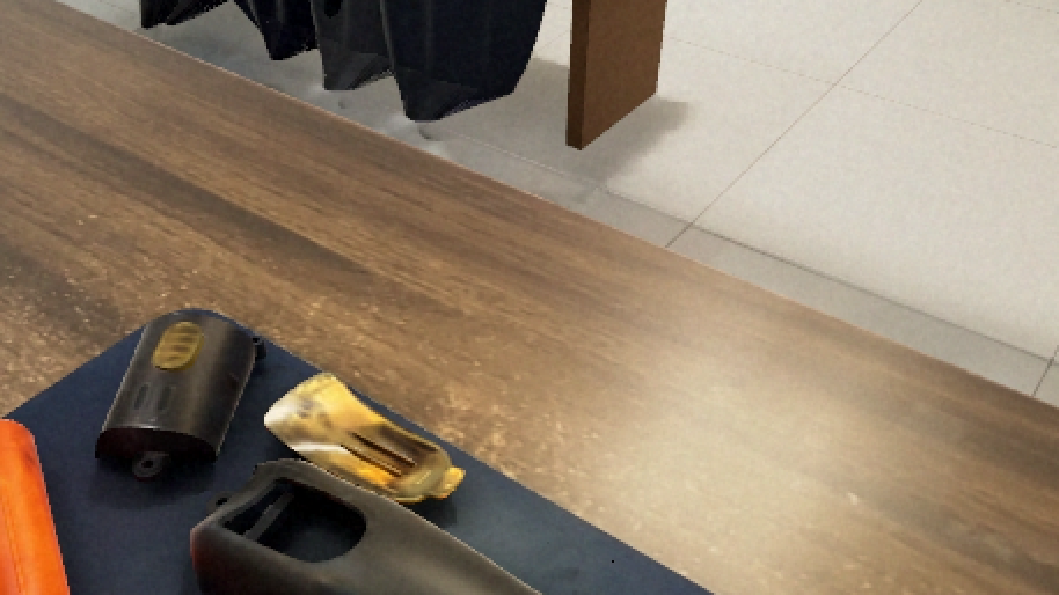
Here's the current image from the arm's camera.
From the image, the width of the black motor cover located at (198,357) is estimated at 0.033 m.
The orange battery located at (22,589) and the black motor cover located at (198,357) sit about 0.083 m from each other.
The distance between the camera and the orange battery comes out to 0.226 m.
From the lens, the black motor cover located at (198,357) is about 0.282 m away.
